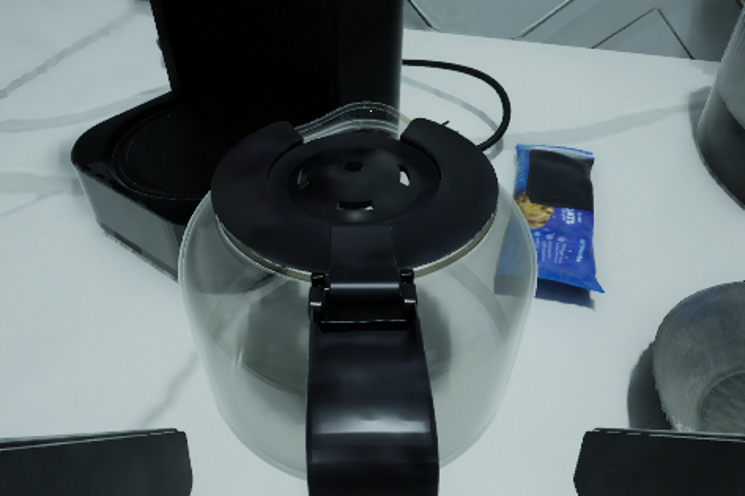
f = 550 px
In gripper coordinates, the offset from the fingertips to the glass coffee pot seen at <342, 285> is 1 cm to the left, 0 cm up and 5 cm forward.
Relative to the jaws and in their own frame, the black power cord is 7 cm to the right, 2 cm up and 37 cm forward.
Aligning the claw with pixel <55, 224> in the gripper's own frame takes 18 cm to the left and 6 cm down.
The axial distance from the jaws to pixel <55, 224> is 23 cm.
